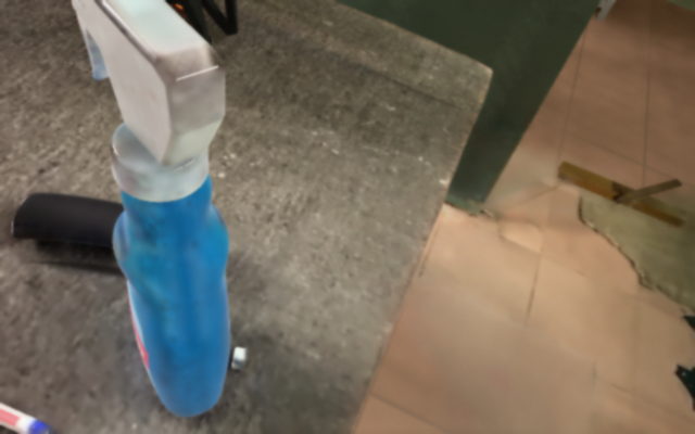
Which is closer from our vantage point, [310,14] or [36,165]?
[36,165]

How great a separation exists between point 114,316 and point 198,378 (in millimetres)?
118

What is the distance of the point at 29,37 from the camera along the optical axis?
51.3cm

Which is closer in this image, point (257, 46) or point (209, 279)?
point (209, 279)

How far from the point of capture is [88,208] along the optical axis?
0.380 metres

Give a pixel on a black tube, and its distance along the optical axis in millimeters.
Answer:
(72,219), 374 millimeters

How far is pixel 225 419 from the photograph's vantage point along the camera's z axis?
341mm

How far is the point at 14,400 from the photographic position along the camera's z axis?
0.322 metres

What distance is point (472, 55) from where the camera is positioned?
1290mm

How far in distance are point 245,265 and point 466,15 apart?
41.25 inches

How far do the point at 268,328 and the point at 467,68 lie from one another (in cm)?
40.9

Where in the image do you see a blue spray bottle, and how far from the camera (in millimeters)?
(175, 336), 251 millimeters

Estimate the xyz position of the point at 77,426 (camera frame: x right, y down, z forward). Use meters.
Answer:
(-0.163, 0.127, 0.321)

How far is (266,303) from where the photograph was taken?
0.396 metres

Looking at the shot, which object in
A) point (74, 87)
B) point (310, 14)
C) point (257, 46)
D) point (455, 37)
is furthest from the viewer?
point (455, 37)

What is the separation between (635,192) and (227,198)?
1.546 m

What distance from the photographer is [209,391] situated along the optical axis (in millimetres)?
303

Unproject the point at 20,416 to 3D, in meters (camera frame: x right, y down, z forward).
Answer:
(-0.190, 0.116, 0.309)

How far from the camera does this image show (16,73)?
482 millimetres
